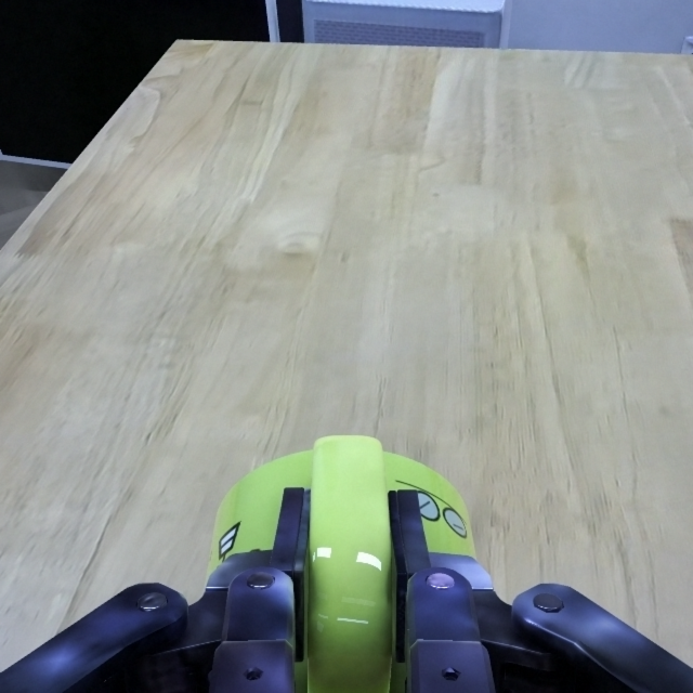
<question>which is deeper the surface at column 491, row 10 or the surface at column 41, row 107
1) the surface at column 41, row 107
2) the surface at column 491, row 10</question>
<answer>1)</answer>
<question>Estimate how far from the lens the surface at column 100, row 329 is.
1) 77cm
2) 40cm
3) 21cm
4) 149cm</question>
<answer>2)</answer>
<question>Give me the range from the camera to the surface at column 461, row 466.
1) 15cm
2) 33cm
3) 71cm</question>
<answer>2)</answer>
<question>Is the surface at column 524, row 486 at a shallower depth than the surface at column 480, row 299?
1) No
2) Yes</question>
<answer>2)</answer>
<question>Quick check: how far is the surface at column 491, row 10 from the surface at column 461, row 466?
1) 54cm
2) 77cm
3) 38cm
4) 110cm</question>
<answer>4)</answer>
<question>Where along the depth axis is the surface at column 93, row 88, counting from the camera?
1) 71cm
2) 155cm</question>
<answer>2)</answer>
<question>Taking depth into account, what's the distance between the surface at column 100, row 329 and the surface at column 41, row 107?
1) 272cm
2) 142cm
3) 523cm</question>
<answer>2)</answer>
